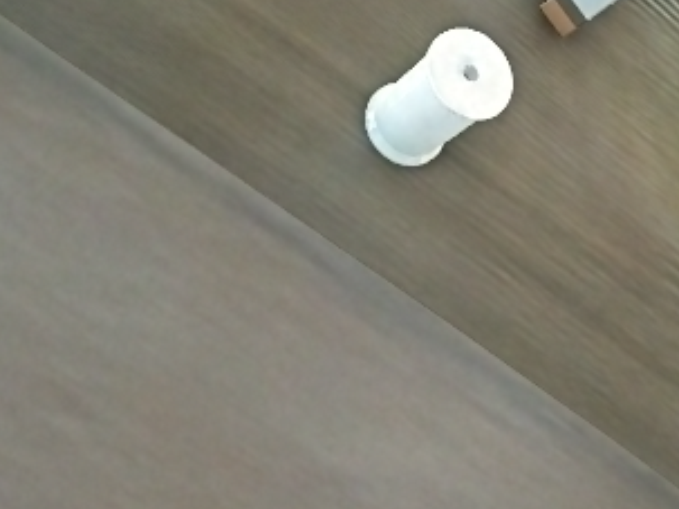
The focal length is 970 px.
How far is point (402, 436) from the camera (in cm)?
16.6
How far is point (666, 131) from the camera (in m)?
0.392
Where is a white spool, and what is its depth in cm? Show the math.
Position in the image: (438, 110)
Edge pixels: (415, 65), (460, 131)
Apparent size = sqrt((460 - 415)^2 + (131 - 65)^2) = 80 px
True size ≈ 2.5 cm
Depth = focal length * true size / apparent size = 970 * 2.5 / 80 = 30.3 cm
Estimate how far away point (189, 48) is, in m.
0.302
